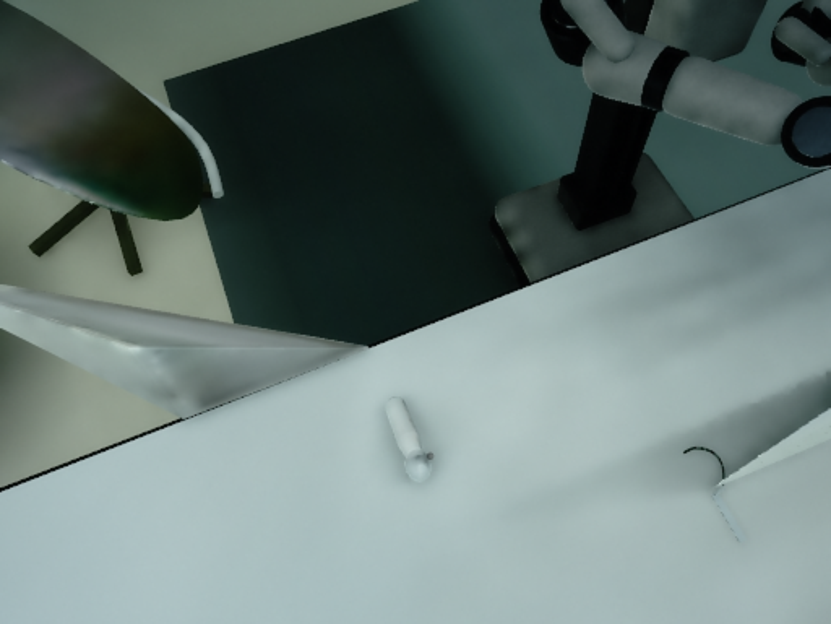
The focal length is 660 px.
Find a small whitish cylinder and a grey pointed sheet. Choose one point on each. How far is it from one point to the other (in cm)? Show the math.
Small whitish cylinder: pixel (395, 413), depth: about 91.9 cm
Grey pointed sheet: pixel (216, 351), depth: about 91.2 cm
Offset in the image plane: about 26.1 cm
Depth offset = 91.9 - 91.2 = 0.7 cm
Straight-line distance = sqrt(offset in the image plane^2 + depth offset^2) = sqrt(26.1^2 + 0.7^2) = 26.1 cm
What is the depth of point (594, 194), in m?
1.627
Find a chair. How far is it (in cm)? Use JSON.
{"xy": [99, 138], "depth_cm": 168.2}
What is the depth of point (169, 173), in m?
1.624
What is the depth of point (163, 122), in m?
1.694
